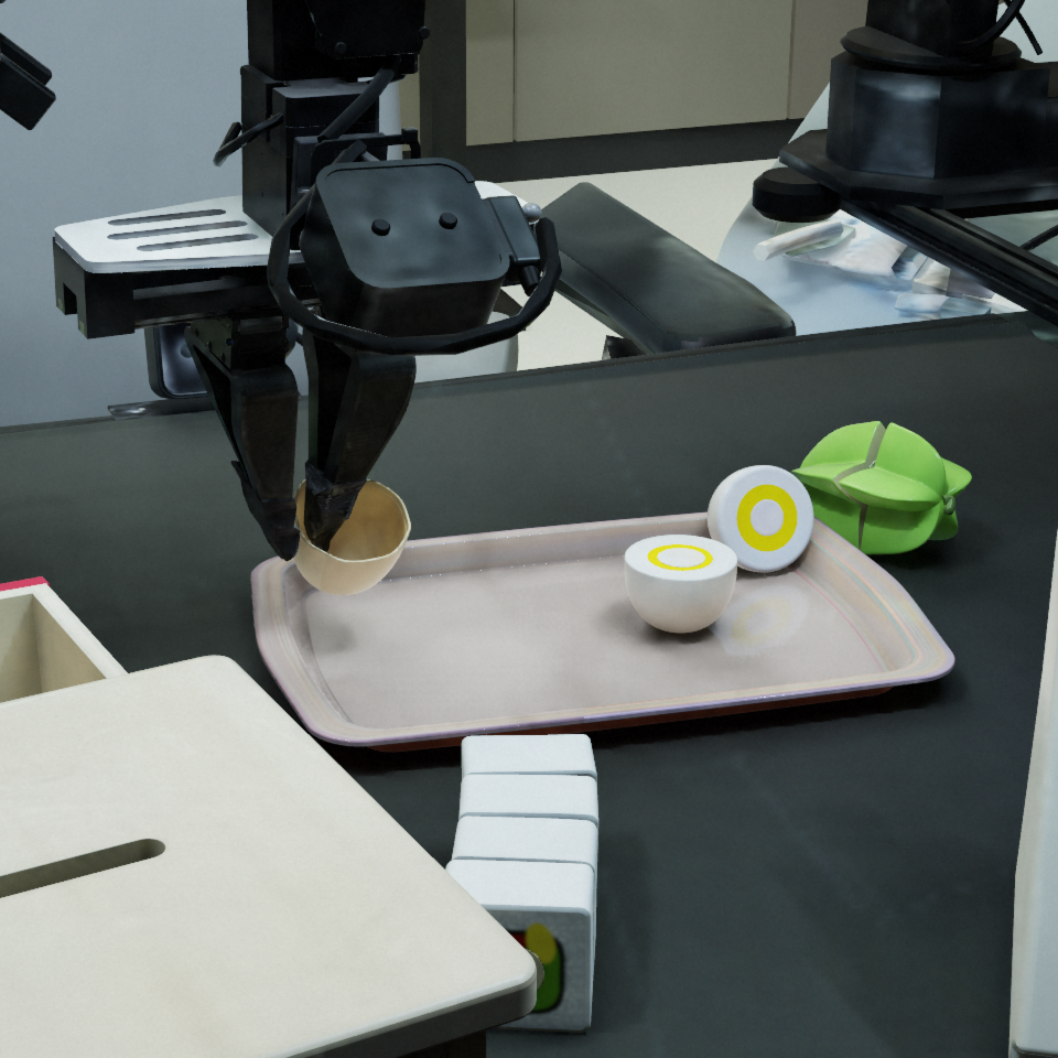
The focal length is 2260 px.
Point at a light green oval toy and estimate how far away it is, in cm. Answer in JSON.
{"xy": [917, 479], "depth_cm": 82.5}
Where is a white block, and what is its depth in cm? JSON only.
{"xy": [482, 840], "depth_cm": 58.8}
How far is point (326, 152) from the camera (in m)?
0.660
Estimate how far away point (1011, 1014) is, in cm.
56.1
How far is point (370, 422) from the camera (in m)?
0.723
